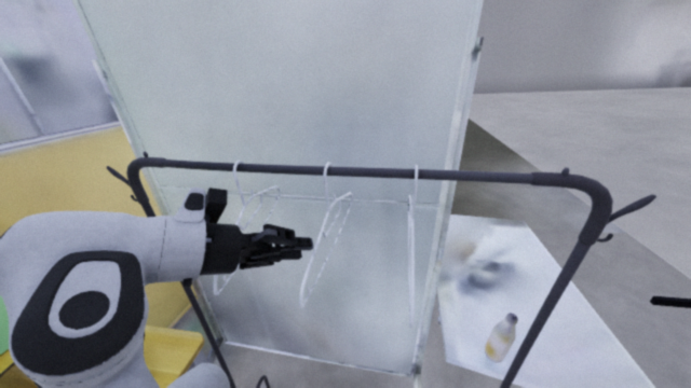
**Which has the lower depth value, the bottle at [499, 336] or the hanger at [302, 286]?**
The hanger.

**camera to the dark clothes rack at [582, 248] longer than camera to point [112, 248]?**
Yes.

**Which sits in front relative to the camera, point [505, 337] or point [402, 171]?**
Point [402, 171].

**If you measured from the camera, would point [301, 300] or point [49, 372] be closer?**
Point [49, 372].

**I want to know how far point [301, 298] is from the camera.**
41.2 cm.

